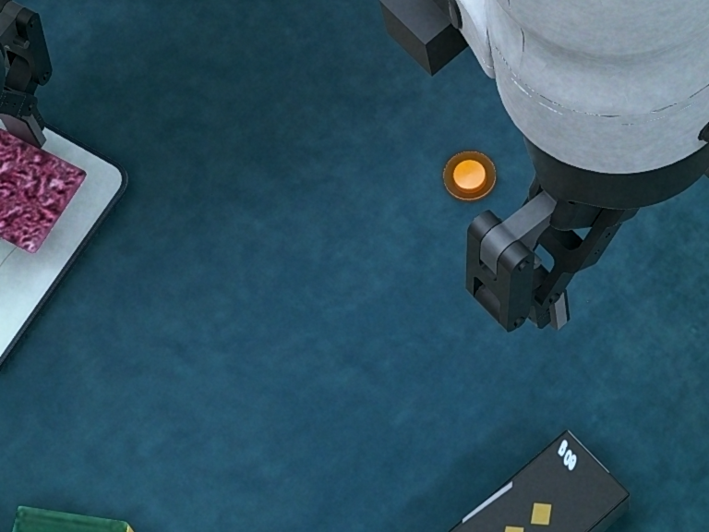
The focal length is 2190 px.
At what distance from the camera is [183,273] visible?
4.099 ft

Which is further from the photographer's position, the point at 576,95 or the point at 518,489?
the point at 518,489

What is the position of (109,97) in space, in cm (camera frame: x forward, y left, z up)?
(129.7, 14.5, 10.0)

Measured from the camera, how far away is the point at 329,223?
1.251m

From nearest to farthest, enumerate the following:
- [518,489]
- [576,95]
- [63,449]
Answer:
[576,95], [518,489], [63,449]

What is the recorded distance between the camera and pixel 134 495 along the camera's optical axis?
1203 millimetres

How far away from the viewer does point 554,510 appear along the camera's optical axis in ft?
3.732

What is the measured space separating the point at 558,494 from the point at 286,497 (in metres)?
0.152

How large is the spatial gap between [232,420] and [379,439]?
3.28 inches

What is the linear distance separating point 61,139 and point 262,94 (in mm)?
121

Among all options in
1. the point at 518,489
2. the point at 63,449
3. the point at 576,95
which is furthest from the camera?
the point at 63,449

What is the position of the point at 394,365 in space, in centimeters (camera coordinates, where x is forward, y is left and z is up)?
(121.4, -2.2, -5.5)

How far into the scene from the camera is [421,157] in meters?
1.260

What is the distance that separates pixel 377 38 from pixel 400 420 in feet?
0.778

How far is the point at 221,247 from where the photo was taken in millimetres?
1253

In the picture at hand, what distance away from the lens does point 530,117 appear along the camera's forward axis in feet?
2.400

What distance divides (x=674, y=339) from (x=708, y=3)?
0.569m

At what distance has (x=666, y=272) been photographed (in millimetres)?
1217

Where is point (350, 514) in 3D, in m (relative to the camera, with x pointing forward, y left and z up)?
(1.185, 0.002, -0.135)

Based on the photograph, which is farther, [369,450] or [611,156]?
[369,450]

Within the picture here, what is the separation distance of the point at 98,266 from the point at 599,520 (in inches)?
12.92

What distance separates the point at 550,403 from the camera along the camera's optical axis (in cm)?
119.6
